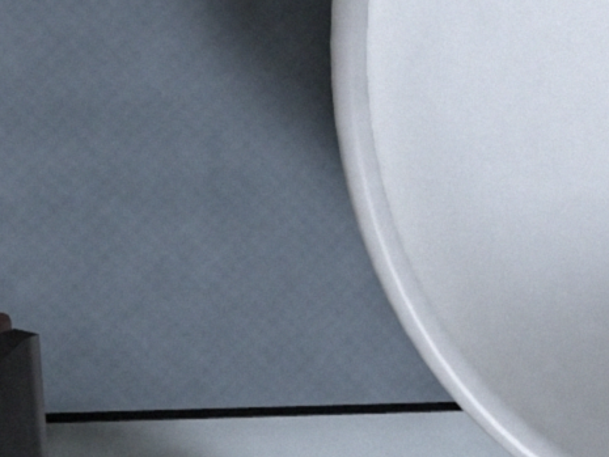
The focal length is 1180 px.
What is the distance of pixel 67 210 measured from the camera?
6.80 inches

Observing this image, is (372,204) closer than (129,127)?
Yes

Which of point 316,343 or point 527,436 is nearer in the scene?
point 527,436

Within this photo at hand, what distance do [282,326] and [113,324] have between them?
0.083ft

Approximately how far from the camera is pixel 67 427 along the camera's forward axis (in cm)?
18.0

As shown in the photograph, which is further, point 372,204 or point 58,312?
point 58,312

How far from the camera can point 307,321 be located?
180mm

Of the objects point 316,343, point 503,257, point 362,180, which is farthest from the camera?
point 316,343

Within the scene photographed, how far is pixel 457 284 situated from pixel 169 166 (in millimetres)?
51

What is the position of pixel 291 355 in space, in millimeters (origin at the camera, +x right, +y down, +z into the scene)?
(-2, 20, 180)

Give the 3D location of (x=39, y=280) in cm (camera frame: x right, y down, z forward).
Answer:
(-3.9, 0.8, 17.4)

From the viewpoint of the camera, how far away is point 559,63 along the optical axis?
0.554ft

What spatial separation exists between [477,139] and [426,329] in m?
0.05

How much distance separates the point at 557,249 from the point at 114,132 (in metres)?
0.07

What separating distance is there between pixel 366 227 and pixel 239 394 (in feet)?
0.22

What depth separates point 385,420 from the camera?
0.19m

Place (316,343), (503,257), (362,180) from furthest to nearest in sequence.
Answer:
1. (316,343)
2. (503,257)
3. (362,180)

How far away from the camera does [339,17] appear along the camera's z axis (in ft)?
0.38

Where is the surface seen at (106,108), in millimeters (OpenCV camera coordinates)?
(-28, -17, 171)

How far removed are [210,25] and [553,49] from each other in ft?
0.16

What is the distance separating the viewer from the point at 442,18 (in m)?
0.16

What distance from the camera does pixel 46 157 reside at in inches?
6.72

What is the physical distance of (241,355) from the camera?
0.18 m
